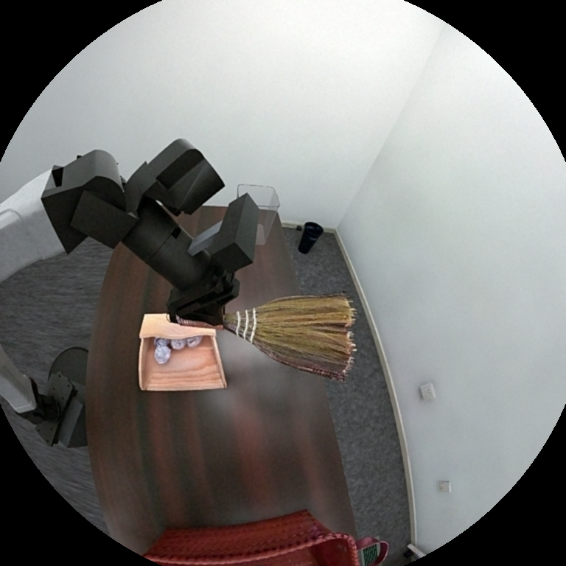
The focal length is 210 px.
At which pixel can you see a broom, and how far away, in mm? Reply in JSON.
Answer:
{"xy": [303, 334], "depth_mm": 311}

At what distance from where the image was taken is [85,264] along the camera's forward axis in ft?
3.748

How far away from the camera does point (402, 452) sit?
0.976 m

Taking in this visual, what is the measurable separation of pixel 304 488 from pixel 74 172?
0.634 m

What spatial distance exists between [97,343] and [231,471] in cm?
43.9

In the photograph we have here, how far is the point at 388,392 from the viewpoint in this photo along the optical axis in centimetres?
124.3

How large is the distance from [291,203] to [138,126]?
1356mm

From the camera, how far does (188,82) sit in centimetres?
76.2

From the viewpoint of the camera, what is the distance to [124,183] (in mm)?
154

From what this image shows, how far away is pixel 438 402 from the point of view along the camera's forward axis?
0.848 m

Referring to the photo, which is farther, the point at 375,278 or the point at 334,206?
the point at 334,206

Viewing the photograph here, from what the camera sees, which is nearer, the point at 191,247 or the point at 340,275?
the point at 191,247

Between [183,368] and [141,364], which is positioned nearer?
[141,364]

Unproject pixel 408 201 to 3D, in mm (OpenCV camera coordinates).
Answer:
(820, -531, 1145)

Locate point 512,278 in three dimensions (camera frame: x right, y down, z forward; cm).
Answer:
(100.6, -1.8, 53.4)

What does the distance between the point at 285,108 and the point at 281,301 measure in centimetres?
133.0

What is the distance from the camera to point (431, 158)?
2.972 feet

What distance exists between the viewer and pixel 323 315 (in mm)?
335
